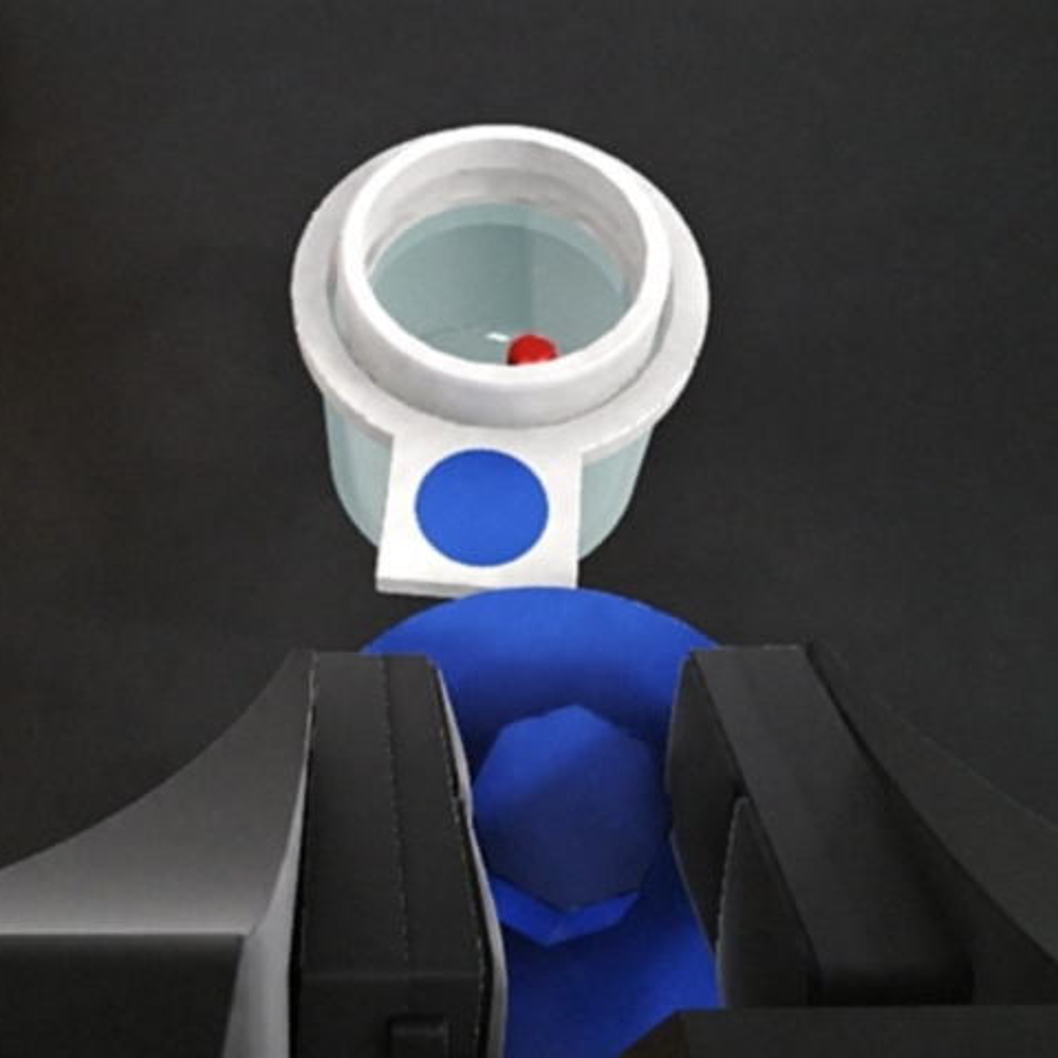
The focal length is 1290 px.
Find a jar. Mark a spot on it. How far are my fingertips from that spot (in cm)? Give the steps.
Where the fingertips would meet: at (558, 737), depth ≈ 11.4 cm
Jar: at (578, 252), depth ≈ 21.2 cm
Ahead = object depth − fingertip depth = 21.2 − 11.4 = 9.8 cm
Right of the fingertips ≈ 1.4 cm
Down from the fingertips ≈ -6.4 cm
Straight-line distance = √(ahead² + right² + down²) = √(9.8² + 1.4² + (-6.4)²) = 11.8 cm
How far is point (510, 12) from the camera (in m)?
0.284
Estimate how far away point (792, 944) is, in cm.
7.7
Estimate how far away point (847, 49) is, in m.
0.280
